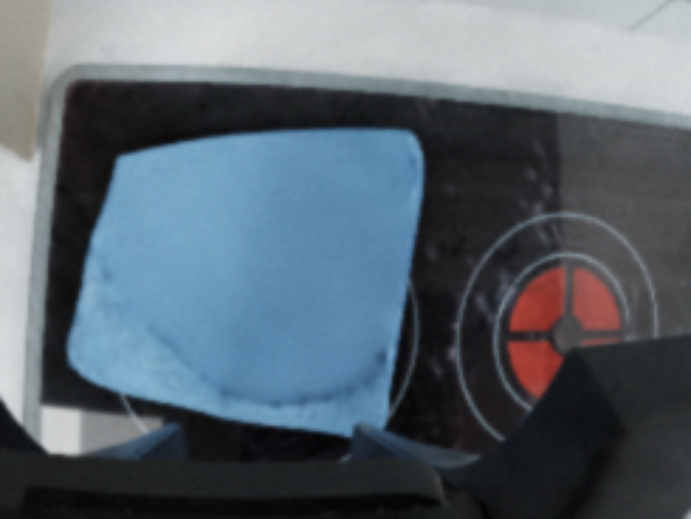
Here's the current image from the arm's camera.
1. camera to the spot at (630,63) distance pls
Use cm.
23.3 centimeters.
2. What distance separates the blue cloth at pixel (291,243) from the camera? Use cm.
19.4 centimeters.
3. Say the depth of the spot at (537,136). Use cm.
21.8 centimeters.
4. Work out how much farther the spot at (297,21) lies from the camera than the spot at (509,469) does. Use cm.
14.4 centimeters.
